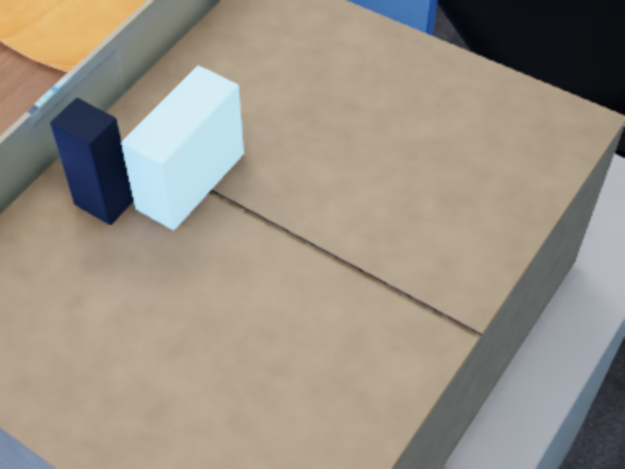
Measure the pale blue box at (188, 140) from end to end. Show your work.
True size ≈ 12.2 cm
Opposite edges: (133, 201), (239, 86)
Apparent size = √((239 - 133)² + (201 - 86)²) = 156 px
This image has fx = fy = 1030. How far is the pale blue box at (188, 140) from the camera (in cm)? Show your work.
Distance from the camera = focal length × true size / apparent size = 1030 × 12.2 / 156 = 80.6 cm
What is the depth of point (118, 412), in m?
0.721
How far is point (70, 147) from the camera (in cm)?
76.2
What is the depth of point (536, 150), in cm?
83.1
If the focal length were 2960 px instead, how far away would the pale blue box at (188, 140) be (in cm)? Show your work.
Distance from the camera = focal length × true size / apparent size = 2960 × 12.2 / 156 = 231.5 cm
